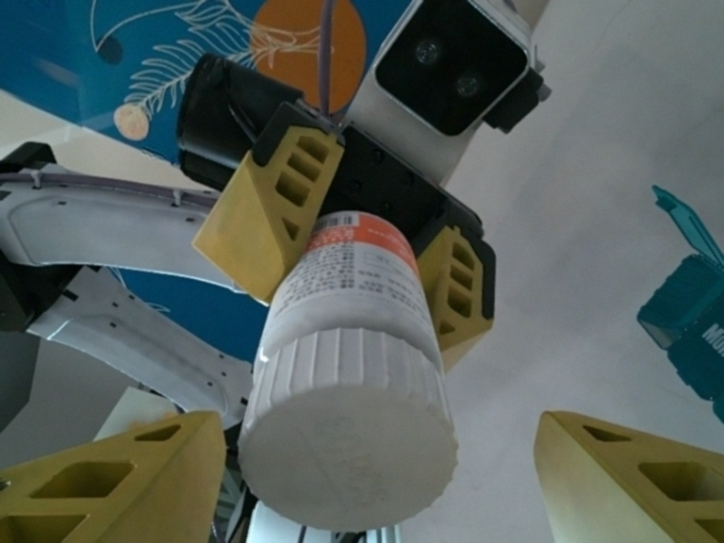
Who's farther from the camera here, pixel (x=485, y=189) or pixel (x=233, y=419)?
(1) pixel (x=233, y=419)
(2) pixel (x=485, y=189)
(2) pixel (x=485, y=189)
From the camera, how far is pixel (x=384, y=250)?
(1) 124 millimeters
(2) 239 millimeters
(1) 124 millimeters
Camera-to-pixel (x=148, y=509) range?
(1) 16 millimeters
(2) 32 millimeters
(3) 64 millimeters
(3) 64 millimeters
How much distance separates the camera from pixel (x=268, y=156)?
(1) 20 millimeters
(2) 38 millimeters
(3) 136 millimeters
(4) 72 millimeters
(3) 136 millimeters
